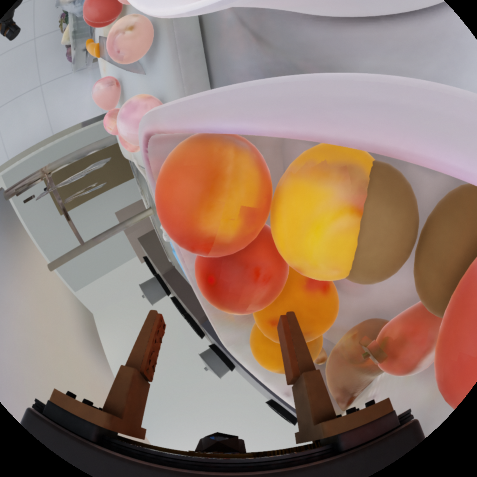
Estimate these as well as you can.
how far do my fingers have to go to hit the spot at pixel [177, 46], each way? 3.6 cm left, 15.8 cm up, 9.8 cm forward
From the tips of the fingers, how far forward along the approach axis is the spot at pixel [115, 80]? about 23.2 cm
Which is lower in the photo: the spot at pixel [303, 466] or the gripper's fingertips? the spot at pixel [303, 466]
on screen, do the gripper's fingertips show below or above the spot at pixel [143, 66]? below
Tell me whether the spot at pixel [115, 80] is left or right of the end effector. left
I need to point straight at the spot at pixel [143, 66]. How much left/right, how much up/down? 8.9 cm left, 16.3 cm up
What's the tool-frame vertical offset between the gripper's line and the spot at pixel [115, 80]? 17.5 cm up
